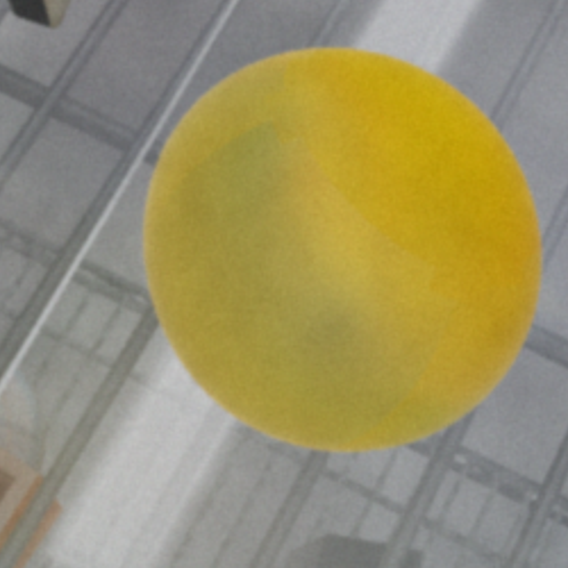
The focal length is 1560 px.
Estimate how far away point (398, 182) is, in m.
0.231
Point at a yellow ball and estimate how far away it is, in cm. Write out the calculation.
Location: (362, 273)
Opposite edges: (341, 48), (341, 452)
Size in pixels = 452 - 48 = 404 px
Actual size ≈ 6.4 cm
Depth = focal length * actual size / size in pixels = 1560 * 6.4 / 404 = 24.7 cm
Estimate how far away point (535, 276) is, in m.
0.252
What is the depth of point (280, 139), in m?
0.233
